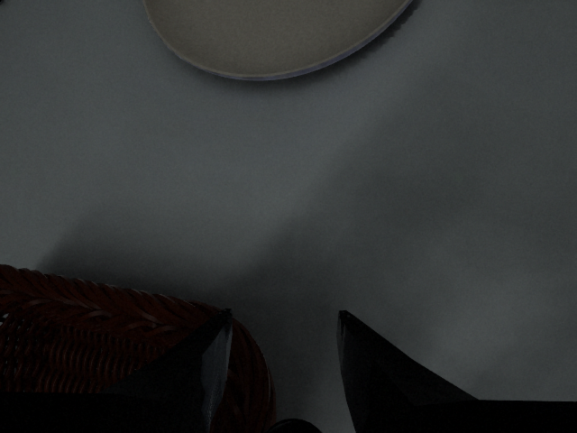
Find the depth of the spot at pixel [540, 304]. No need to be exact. About 20 centimeters from the camera.
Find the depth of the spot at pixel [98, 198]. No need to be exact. About 28 centimeters from the camera.
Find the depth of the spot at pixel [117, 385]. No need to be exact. About 8 centimeters from the camera.
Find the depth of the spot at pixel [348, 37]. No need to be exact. About 25 centimeters from the camera.
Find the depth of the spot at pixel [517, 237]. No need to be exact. About 20 centimeters from the camera.
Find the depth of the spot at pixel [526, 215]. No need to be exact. About 21 centimeters from the camera.
